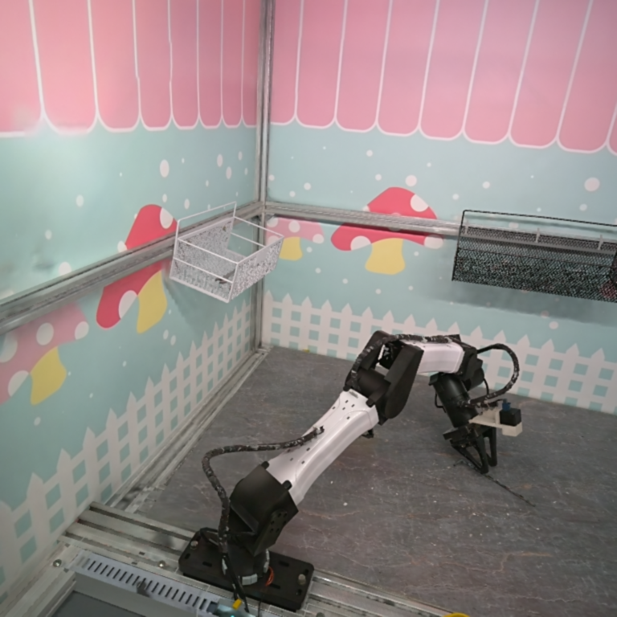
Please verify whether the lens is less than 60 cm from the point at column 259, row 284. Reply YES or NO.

NO

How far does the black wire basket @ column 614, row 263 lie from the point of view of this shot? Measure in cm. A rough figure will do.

About 115 cm from the camera.

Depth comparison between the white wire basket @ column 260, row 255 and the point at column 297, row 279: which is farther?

Farther: the point at column 297, row 279

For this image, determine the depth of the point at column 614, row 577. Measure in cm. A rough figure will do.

The point at column 614, row 577 sits about 81 cm away.

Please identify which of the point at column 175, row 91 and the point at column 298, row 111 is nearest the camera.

The point at column 175, row 91, by the look of it.

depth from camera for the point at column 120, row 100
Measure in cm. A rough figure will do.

The camera is 78 cm from the point at column 120, row 100.

